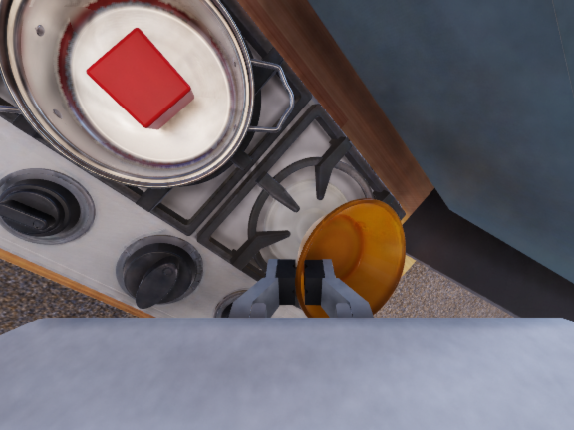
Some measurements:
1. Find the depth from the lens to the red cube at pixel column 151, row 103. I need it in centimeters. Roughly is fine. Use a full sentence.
The red cube at pixel column 151, row 103 lies at roughly 11 cm from the camera.
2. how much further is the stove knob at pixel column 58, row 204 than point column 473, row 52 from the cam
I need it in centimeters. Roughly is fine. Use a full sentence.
Behind point column 473, row 52, at a greater camera distance, sits the stove knob at pixel column 58, row 204, by 8 cm.
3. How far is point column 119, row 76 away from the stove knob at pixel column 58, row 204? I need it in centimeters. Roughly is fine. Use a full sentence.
Measured in 3D, the distance from point column 119, row 76 to the stove knob at pixel column 58, row 204 is 9 cm.
